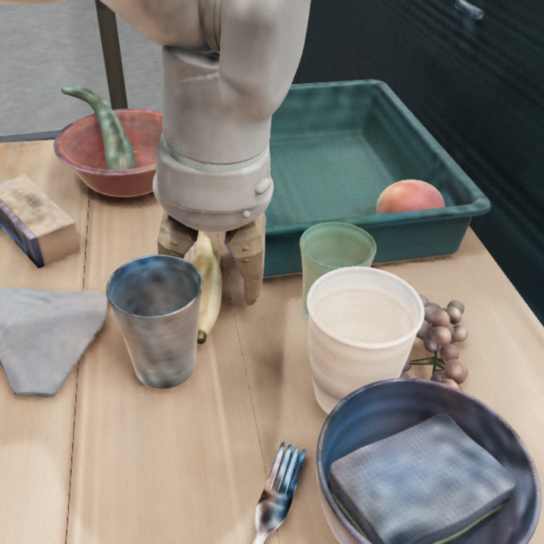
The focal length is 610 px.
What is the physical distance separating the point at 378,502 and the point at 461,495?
0.055 m

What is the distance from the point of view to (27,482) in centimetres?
45.7

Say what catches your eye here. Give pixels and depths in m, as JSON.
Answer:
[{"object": "white cup", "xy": [359, 345], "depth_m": 0.423}, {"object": "metal utensil", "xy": [271, 504], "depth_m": 0.445}, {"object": "grey towel", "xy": [66, 328], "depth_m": 0.568}, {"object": "green cucumber", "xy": [114, 142], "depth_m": 0.744}, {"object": "eraser", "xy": [51, 235], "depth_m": 0.632}, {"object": "metal cup", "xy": [146, 309], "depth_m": 0.533}]

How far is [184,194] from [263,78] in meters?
0.118

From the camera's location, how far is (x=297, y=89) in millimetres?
833

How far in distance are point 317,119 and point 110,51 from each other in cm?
58.6

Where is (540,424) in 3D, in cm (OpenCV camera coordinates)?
(22.5, 12.8, 51.0)

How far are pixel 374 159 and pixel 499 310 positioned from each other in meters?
0.306

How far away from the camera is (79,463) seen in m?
0.470

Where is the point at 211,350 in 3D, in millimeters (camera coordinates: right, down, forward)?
(-56, 73, 563)

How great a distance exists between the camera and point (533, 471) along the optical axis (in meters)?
0.388

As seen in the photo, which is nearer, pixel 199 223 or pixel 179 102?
pixel 179 102

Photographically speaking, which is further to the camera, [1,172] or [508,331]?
[1,172]

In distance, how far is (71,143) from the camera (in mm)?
753

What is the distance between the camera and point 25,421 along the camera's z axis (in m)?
0.498

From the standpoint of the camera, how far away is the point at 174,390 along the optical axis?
526 mm

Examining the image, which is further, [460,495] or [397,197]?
[397,197]

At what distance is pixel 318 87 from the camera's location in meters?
0.838
